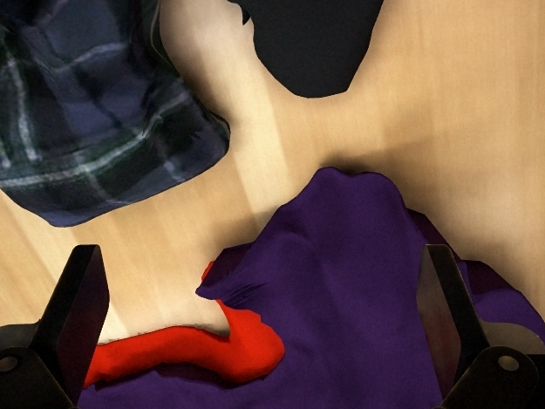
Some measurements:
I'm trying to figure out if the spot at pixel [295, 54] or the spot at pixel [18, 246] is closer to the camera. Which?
That would be the spot at pixel [295, 54].
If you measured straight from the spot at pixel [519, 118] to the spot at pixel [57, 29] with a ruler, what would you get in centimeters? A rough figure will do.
roughly 23 centimeters
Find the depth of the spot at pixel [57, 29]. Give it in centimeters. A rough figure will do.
20 centimeters.
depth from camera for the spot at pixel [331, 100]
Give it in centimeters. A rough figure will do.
Close to 30 centimeters.
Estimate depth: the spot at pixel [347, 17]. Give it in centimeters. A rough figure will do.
25 centimeters.
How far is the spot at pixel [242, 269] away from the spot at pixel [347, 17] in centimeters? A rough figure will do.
~14 centimeters
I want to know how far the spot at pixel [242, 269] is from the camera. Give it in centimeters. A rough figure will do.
33 centimeters or so.
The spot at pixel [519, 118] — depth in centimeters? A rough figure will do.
Its depth is about 31 centimeters.
